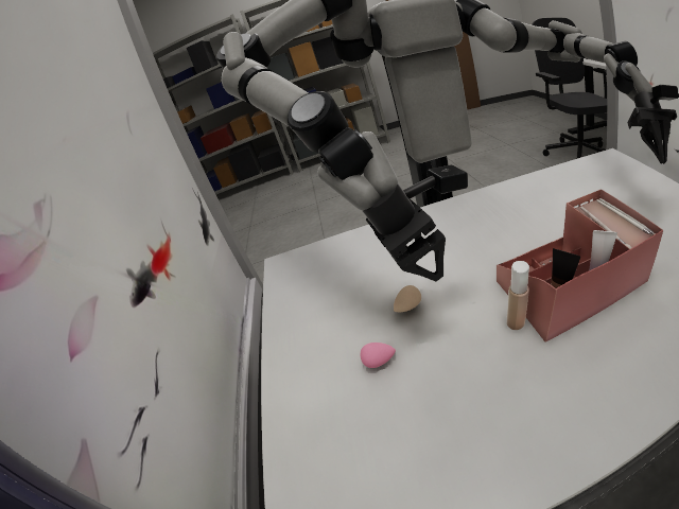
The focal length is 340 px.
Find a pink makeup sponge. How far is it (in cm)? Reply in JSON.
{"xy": [372, 358], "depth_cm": 48.8}
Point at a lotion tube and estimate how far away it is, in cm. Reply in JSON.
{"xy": [602, 257], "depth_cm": 39.8}
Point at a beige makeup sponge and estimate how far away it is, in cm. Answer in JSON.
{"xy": [402, 299], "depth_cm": 56.7}
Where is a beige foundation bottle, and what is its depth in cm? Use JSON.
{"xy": [519, 312], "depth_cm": 45.2}
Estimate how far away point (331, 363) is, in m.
0.542
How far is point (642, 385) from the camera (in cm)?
31.8
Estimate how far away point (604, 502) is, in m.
0.629
